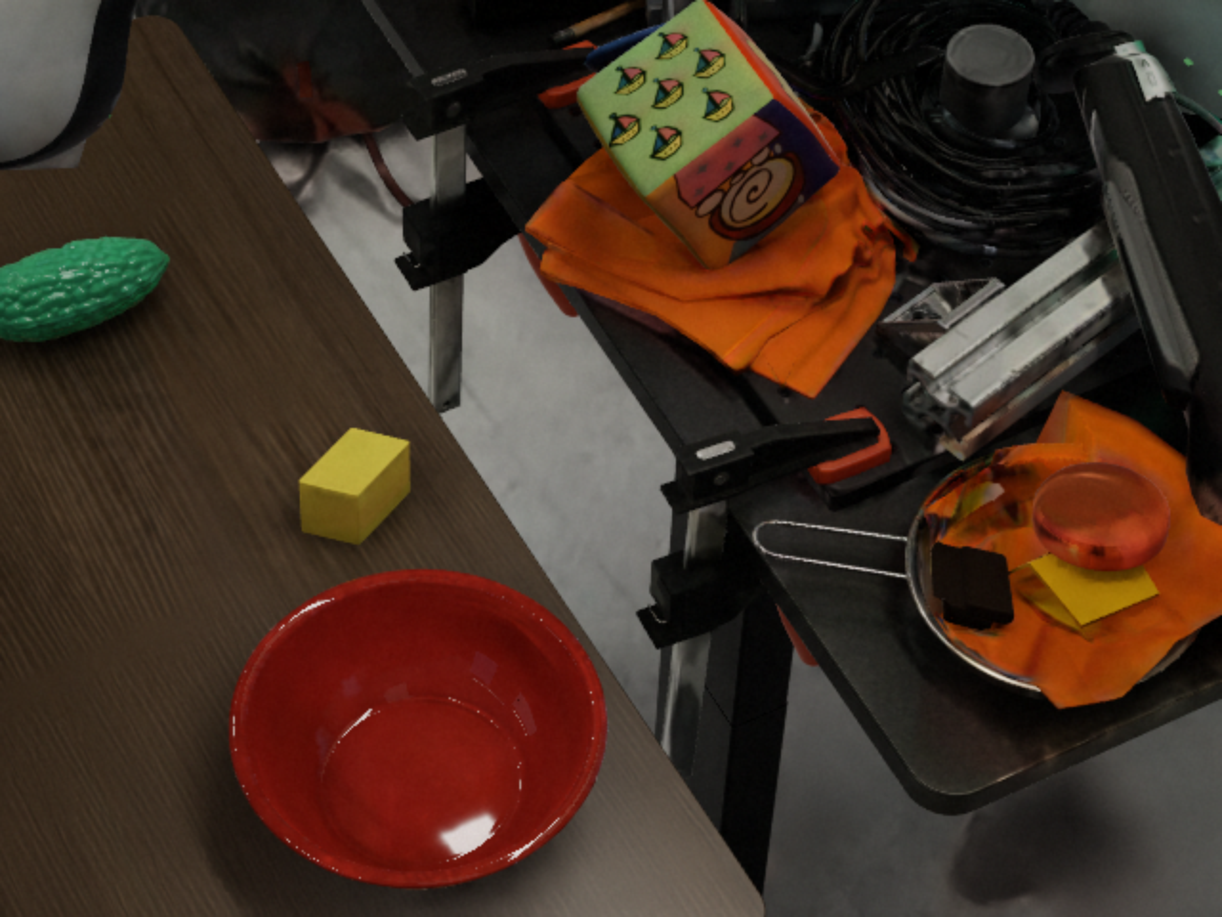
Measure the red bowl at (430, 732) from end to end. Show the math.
Actual size ≈ 15.8 cm
Edge pixels: (229, 729), (606, 729)
Apparent size = 606 - 229 = 377 px
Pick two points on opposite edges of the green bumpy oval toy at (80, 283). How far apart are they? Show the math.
Actual size ≈ 4.2 cm
Edge pixels: (68, 242), (93, 326)
Apparent size = √((93 - 68)² + (326 - 242)²) = 88 px
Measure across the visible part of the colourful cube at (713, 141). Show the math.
Actual size ≈ 11.4 cm
Edge pixels: (631, 34), (779, 225)
Apparent size = √((779 - 631)² + (225 - 34)²) = 242 px
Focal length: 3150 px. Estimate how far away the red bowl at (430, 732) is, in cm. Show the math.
Distance from the camera = focal length × actual size / apparent size = 3150 × 15.8 / 377 = 132.0 cm
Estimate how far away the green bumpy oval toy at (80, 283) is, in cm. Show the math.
Distance from the camera = focal length × actual size / apparent size = 3150 × 4.2 / 88 = 150.3 cm
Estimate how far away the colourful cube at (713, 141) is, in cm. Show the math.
Distance from the camera = focal length × actual size / apparent size = 3150 × 11.4 / 242 = 148.4 cm
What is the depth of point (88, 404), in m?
1.494
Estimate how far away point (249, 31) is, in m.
2.475
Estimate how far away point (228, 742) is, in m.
1.379
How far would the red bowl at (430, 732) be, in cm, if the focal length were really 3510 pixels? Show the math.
Distance from the camera = focal length × actual size / apparent size = 3510 × 15.8 / 377 = 147.1 cm
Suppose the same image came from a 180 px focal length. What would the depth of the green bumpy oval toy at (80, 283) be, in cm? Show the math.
Distance from the camera = focal length × actual size / apparent size = 180 × 4.2 / 88 = 8.6 cm
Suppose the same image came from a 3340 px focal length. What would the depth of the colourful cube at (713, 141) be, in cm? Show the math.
Distance from the camera = focal length × actual size / apparent size = 3340 × 11.4 / 242 = 157.3 cm
